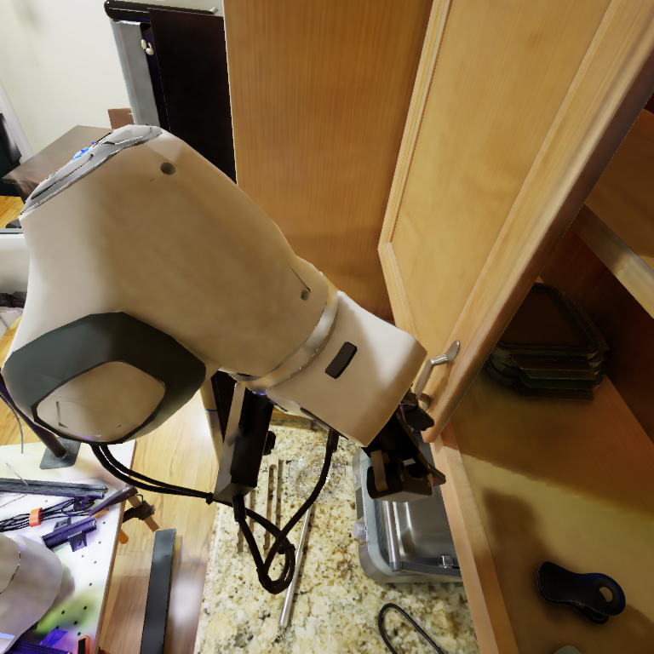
camera range to the wire skimmer at pixel (x=281, y=622) (metres) ... 0.730
lens-to-refrigerator door at pixel (x=126, y=47) distance (metres) ... 0.571
sensor-to-spot at pixel (x=593, y=295) distance (metres) ... 0.623
the black clamp at pixel (x=584, y=586) to the refrigerator door at pixel (x=126, y=47) dist (metres) ... 0.886
true distance the spot at pixel (x=593, y=295) to the wire skimmer at pixel (x=281, y=622) (metres) ... 0.819
direct distance the spot at pixel (x=318, y=371)–the spot at pixel (x=530, y=365) (metres) ... 0.416
depth of the black clamp at pixel (x=584, y=586) (metres) ... 0.360
more distant of the spot at pixel (x=591, y=75) / the spot at pixel (x=530, y=365) ... spot at pixel (x=530, y=365)
